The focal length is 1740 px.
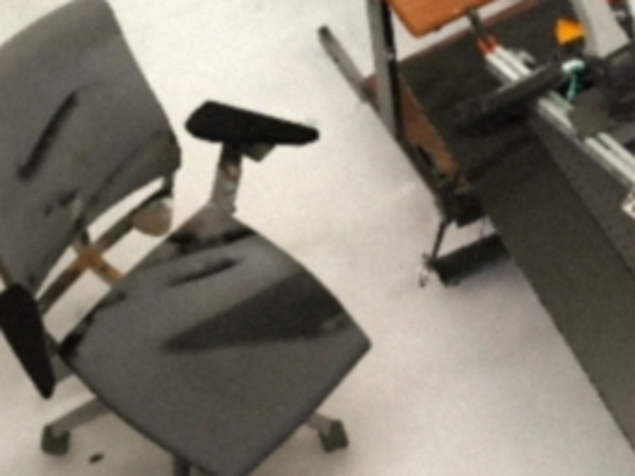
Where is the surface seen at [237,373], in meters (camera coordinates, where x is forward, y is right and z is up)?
(3.414, -0.156, -0.264)

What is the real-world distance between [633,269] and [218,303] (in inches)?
32.49

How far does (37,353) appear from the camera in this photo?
3.159 meters

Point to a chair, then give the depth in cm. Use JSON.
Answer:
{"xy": [56, 95], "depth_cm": 329.2}

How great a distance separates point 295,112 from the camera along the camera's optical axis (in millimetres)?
4365

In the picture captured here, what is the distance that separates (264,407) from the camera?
3.375m

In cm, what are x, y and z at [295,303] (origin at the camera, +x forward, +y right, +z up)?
(348.1, -4.3, -13.0)

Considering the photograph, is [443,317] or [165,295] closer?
[165,295]

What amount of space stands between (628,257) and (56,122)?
43.06 inches

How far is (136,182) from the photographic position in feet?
11.655

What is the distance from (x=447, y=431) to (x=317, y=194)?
0.704 m

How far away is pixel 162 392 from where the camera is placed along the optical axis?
11.178ft

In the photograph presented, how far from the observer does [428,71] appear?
11.479 feet

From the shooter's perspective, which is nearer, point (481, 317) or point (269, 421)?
point (269, 421)

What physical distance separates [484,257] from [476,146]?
67.4 cm

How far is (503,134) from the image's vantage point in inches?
133.84

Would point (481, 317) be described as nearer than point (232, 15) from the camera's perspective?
Yes

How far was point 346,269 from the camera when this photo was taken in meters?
4.103
